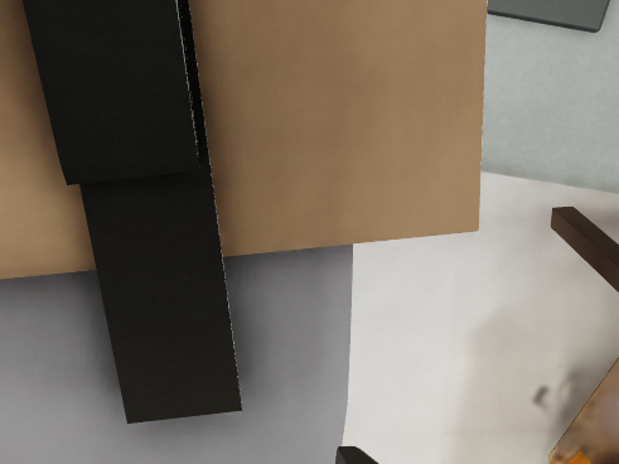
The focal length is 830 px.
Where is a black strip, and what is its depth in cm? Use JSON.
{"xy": [112, 75], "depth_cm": 13.6}
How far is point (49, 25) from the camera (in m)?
0.132
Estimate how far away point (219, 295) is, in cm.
16.0
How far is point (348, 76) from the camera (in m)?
0.147
